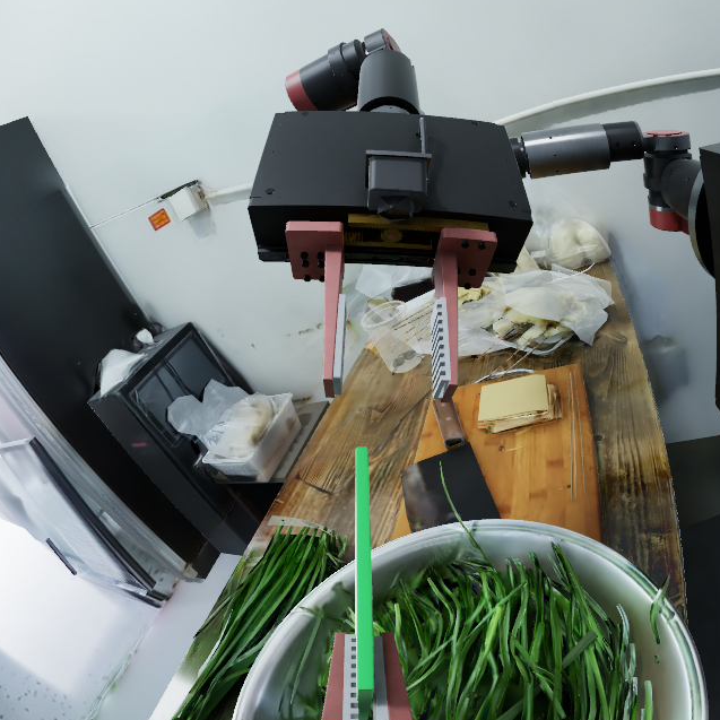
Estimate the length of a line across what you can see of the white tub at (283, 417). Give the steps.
Actual size ≈ 31.7 cm
Opposite edges: (226, 477), (297, 414)
Size in pixels = √((297 − 226)² + (477 − 414)²) = 95 px
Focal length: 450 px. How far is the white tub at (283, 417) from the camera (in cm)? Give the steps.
Distance = focal length × actual size / size in pixels = 450 × 31.7 / 95 = 150.2 cm
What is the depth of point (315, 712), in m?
0.370
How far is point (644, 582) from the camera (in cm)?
26.7
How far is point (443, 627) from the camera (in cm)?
36.9
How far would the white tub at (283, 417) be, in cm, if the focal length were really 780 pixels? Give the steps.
Distance = focal length × actual size / size in pixels = 780 × 31.7 / 95 = 260.3 cm
